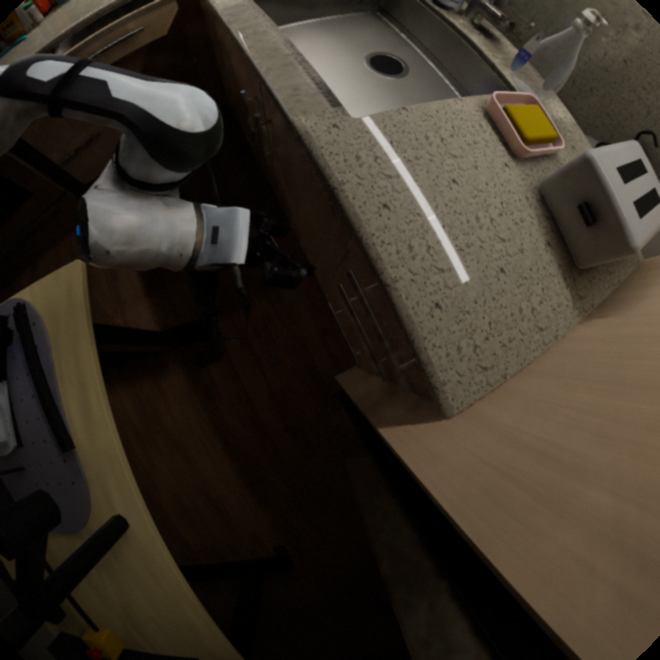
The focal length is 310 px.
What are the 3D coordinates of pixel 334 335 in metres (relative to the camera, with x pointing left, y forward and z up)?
(-0.019, 1.226, -0.022)

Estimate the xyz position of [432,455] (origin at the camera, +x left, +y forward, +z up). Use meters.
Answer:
(-0.114, 0.314, -0.139)

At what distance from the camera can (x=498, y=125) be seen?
0.394 metres

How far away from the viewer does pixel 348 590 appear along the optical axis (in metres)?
1.187

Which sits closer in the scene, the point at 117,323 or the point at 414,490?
the point at 414,490

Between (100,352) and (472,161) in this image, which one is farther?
(100,352)

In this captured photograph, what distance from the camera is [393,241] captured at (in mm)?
375

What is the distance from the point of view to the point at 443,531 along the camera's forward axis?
10.07 inches

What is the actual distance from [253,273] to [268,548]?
123.9 centimetres

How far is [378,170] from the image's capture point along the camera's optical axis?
0.377 meters

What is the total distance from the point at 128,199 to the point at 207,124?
110 mm

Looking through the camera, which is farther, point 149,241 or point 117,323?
point 117,323

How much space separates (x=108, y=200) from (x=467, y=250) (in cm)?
43.3

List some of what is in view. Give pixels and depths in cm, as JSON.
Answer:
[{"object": "white toaster", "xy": [607, 220], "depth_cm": 29.5}, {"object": "cabinet door", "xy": [287, 156], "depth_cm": 61.5}, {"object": "soap dispenser", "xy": [539, 75], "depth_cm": 34.8}, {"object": "pink sponge holder", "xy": [497, 104], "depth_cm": 36.4}]

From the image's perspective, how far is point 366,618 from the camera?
3.893 feet

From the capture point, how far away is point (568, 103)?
0.419m

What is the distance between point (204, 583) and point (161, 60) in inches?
91.42

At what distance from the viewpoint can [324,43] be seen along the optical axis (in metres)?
0.543
